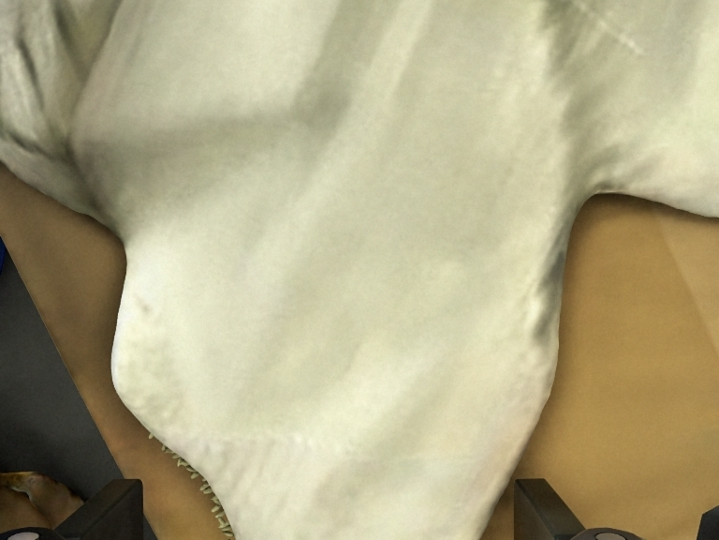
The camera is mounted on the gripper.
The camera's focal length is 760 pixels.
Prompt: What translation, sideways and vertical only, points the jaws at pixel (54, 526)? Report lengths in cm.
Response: 16.2 left; 9.0 down

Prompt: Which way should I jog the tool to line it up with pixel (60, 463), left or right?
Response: left

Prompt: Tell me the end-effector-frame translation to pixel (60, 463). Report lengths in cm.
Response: 17.1 left; 6.4 down; 26.5 forward

